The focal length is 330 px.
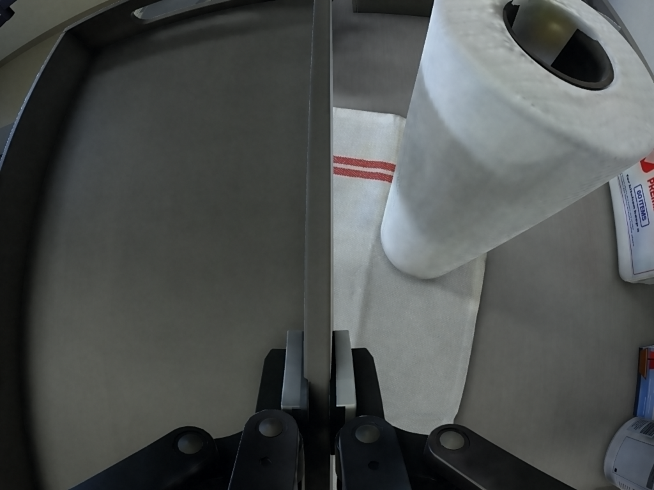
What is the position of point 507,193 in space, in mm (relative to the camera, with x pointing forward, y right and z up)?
(103, 64, 18)

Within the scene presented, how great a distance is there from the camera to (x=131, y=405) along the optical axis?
4.57 inches

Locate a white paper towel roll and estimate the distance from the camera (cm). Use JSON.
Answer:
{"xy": [555, 107], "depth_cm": 6.6}

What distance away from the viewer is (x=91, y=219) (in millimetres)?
141

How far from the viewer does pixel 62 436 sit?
0.11 meters

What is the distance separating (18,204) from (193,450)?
0.633ft

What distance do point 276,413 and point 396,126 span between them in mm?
373

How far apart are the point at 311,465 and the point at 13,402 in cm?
19.2

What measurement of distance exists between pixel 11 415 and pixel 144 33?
27.2 centimetres

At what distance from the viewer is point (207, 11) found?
17.1 cm

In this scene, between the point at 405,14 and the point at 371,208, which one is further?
the point at 405,14

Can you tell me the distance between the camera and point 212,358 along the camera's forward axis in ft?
0.39

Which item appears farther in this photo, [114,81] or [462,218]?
[114,81]

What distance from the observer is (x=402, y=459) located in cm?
5.4

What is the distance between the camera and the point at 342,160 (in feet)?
1.23

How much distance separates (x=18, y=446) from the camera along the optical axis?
0.350 feet

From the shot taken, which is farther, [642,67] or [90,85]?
[90,85]

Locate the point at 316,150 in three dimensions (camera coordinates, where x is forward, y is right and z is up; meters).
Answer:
(0.095, -0.003, 0.028)
